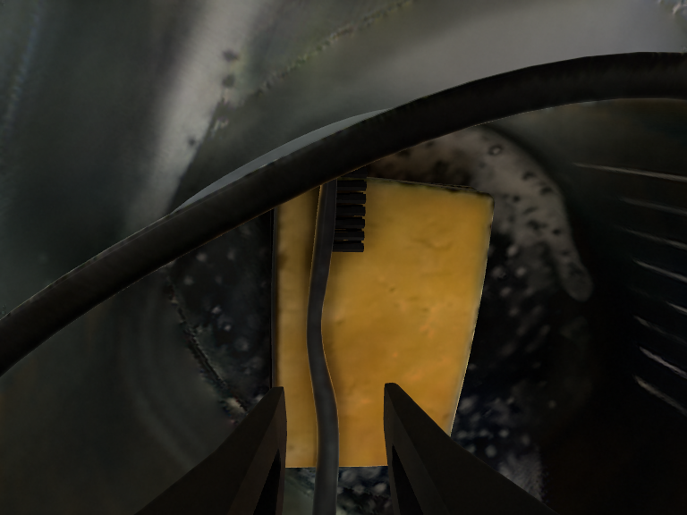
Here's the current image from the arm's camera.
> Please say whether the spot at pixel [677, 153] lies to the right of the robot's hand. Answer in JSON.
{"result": true}
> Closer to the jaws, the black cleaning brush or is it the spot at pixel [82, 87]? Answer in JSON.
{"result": "black cleaning brush"}
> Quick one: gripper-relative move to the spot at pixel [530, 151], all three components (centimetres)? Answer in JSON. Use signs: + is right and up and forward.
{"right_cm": 7.3, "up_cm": 5.3, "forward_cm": 6.8}
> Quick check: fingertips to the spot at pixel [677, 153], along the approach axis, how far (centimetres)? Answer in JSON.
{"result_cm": 0.9}
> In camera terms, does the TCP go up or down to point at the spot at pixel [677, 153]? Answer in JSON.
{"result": "up"}
